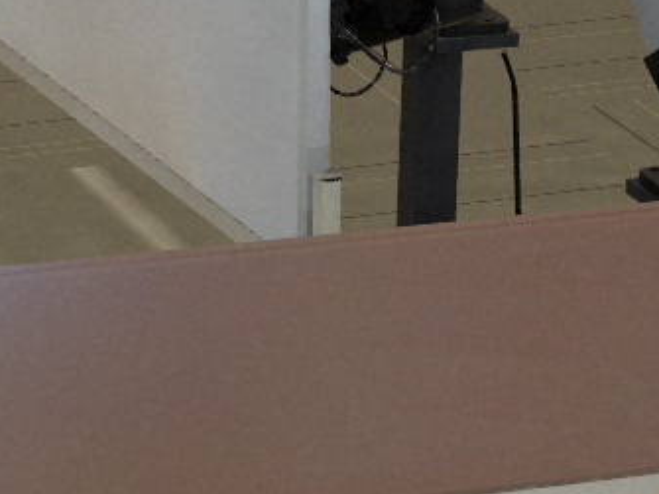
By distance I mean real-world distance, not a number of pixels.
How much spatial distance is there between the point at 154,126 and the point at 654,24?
17.26 inches

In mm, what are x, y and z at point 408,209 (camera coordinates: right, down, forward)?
(73, -35, 4711)

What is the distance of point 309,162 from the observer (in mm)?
3937

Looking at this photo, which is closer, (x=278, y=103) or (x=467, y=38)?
(x=278, y=103)

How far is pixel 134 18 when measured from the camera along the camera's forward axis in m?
4.24

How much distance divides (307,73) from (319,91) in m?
0.02

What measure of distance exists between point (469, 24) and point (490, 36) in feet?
0.07

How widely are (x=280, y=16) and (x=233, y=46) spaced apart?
105 millimetres

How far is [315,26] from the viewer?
3.90m

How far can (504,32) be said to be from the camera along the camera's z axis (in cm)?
458.3

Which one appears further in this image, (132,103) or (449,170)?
(449,170)

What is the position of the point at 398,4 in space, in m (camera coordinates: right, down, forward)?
(0.057, -0.202, 4.252)

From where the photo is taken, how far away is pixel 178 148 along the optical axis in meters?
4.19

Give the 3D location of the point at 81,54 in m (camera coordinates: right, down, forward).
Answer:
(-0.212, -0.165, 4.363)

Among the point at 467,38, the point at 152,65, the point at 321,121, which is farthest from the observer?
the point at 467,38

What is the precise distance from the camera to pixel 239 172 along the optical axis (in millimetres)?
4074

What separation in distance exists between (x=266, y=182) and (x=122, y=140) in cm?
29.8

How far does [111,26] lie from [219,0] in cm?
24.6

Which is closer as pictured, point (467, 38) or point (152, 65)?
point (152, 65)

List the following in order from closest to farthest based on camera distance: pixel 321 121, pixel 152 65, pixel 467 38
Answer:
pixel 321 121, pixel 152 65, pixel 467 38

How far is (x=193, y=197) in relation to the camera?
4162mm

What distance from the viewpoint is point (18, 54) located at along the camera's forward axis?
4505 millimetres

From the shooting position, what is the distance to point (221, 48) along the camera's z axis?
4073mm
